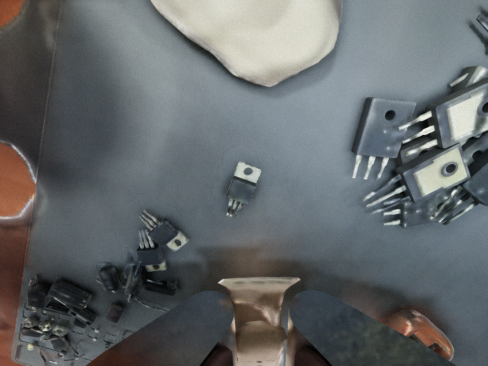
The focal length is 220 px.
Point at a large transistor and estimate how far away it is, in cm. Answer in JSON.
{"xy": [376, 127], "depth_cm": 8.1}
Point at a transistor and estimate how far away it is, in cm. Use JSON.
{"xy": [131, 283], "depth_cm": 10.5}
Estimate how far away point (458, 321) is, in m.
0.127
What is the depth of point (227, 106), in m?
0.084
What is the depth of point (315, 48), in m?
0.065
